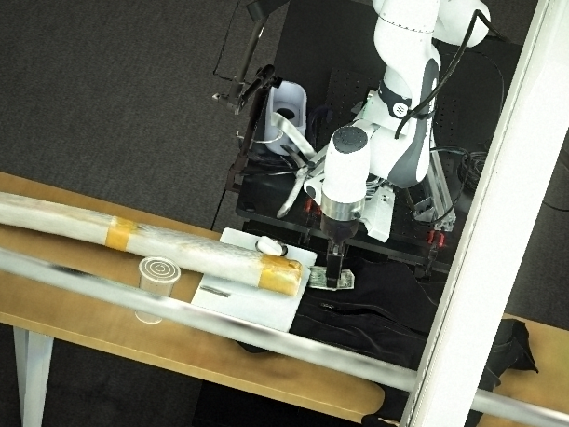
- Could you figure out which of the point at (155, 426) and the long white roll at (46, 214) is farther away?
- The point at (155, 426)
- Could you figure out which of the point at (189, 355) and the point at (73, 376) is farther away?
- The point at (73, 376)
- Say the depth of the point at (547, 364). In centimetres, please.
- 460 cm
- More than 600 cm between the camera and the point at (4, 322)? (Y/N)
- N
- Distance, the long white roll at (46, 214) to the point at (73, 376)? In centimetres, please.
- 92 cm
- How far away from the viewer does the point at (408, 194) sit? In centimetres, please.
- 450 cm
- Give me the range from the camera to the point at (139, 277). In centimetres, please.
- 453 cm
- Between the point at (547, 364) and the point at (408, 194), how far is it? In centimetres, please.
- 46 cm
